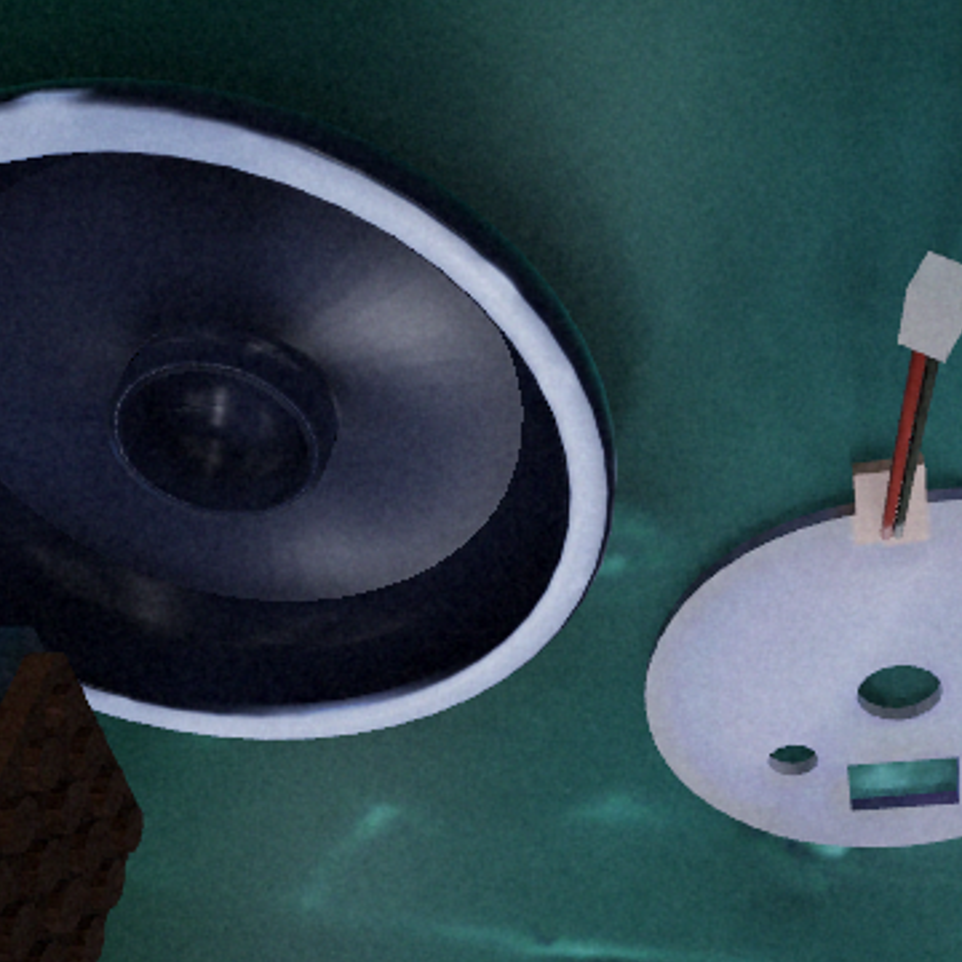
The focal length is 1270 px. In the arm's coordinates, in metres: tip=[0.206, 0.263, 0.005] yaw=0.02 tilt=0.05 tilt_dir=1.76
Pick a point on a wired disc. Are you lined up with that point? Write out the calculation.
Wired disc: pixel (730, 680)
Where the gripper would land: (662, 421)
Gap right in the picture ≈ 0.006 m
Gap up in the picture ≈ -0.032 m
Picture right, in the arm's axes = (cos(yaw), sin(yaw)) = (cos(0.02), sin(0.02)) = (1.000, 0.020)
Picture up, in the arm's axes = (-sin(yaw), cos(yaw)) = (-0.020, 1.000)
Move = gap right × picture right + gap up × picture up = 0.006 × (1.000, 0.020) + (-0.032) × (-0.020, 1.000) = (0.007, -0.032) m
Target = tip + move = (0.206, 0.263) + (0.007, -0.032) = (0.213, 0.231) m
Distance to move = √(0.007² + (-0.032)²) = 0.033 m
Lined up (within 0.02 m)? 0.033 ≥ 0.02, so no
